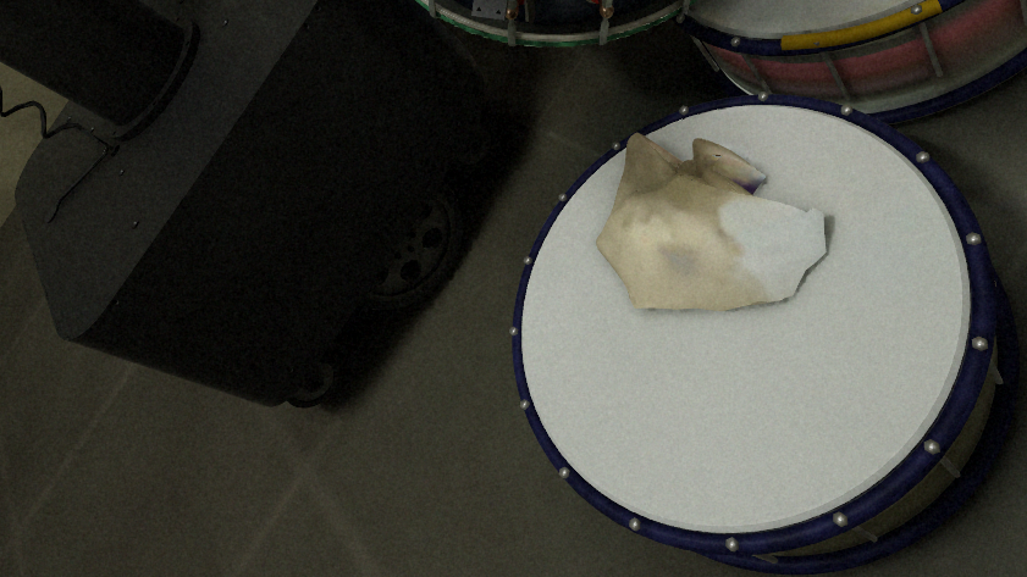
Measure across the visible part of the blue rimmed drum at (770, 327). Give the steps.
Real span ≈ 39.4 cm
Endpoints: (721, 563), (818, 99)
Apparent span = √((818 − 721)² + (563 − 99)²) = 474 px
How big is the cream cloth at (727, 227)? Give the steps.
Real span ≈ 18.9 cm
Endpoints: (608, 218), (824, 235)
Apparent span = √((824 − 608)² + (235 − 218)²) = 217 px
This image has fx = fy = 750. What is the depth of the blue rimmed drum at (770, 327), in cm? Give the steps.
Distance = focal length × real span / apparent span = 750 × 39.4 / 474 = 62.3 cm
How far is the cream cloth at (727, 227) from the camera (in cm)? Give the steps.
Distance = focal length × real span / apparent span = 750 × 18.9 / 217 = 65.3 cm
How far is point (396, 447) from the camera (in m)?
0.994
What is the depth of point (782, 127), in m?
0.678
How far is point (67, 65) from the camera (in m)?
0.890
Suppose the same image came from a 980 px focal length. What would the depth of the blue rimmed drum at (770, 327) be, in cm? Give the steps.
Distance = focal length × real span / apparent span = 980 × 39.4 / 474 = 81.5 cm
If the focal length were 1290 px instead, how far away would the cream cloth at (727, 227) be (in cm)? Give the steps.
Distance = focal length × real span / apparent span = 1290 × 18.9 / 217 = 112.4 cm
